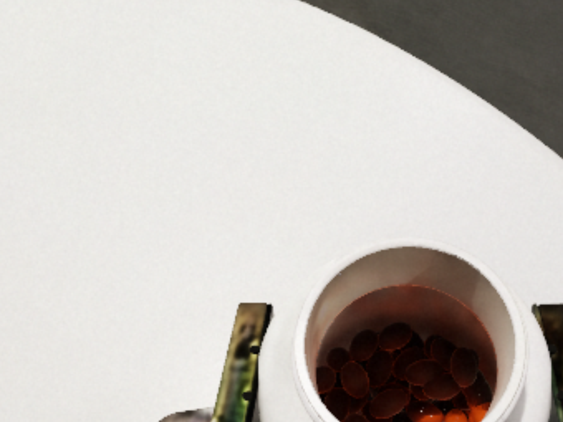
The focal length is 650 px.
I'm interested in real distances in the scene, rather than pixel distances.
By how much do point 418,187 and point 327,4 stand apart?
1.580 metres

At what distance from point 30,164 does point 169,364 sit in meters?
0.100

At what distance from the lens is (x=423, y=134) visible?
22.3cm

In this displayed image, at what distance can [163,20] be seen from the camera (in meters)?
0.267

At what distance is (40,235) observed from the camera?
8.82 inches

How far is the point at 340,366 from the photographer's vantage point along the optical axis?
0.166 m

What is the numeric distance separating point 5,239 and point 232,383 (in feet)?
0.473

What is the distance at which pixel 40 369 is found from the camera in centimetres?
20.0

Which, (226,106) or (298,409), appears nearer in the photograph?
(298,409)

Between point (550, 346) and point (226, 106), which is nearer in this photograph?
point (550, 346)

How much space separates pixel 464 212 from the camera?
207 mm

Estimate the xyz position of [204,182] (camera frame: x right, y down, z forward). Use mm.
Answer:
(-27, -10, 225)

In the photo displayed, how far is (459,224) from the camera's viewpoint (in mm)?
205

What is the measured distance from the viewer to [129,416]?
0.190m

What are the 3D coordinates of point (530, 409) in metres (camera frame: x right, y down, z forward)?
(0.043, 0.035, 0.104)

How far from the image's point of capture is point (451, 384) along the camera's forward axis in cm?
15.7

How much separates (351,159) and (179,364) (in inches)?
3.56

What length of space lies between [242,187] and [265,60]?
0.058m

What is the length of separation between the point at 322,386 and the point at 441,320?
35 millimetres

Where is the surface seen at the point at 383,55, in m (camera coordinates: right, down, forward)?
(0.039, -0.060, 0.243)
